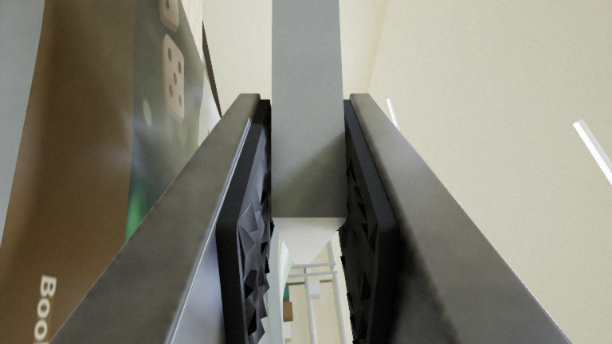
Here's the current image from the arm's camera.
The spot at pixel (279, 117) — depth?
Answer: 0.061 m
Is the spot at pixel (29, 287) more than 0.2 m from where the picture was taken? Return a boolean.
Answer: false
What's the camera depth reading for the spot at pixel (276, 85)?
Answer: 0.063 m
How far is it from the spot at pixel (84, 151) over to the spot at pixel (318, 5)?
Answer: 0.065 m
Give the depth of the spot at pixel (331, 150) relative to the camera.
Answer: 0.060 m
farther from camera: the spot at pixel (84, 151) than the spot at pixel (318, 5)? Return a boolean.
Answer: true
